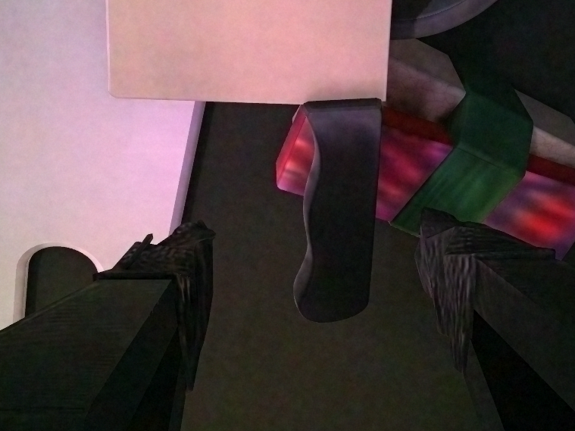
The depth of pixel (354, 97) is 14.5 centimetres.
Along the camera's viewing axis, pixel (158, 283) is 11.5 centimetres out.
The direct distance between pixel (176, 295) and pixel (551, 416) works out to 5.8 centimetres.
Pixel (322, 69) lies at a distance from pixel (158, 283) of about 5.2 centimetres.
The distance from the camera to pixel (479, 201) is 18.9 centimetres.
Pixel (322, 69) is more remote from the camera than pixel (176, 295) by 2.3 centimetres.
Measured in 3D, the distance from pixel (507, 155) to pixel (354, 97) is 5.6 centimetres.
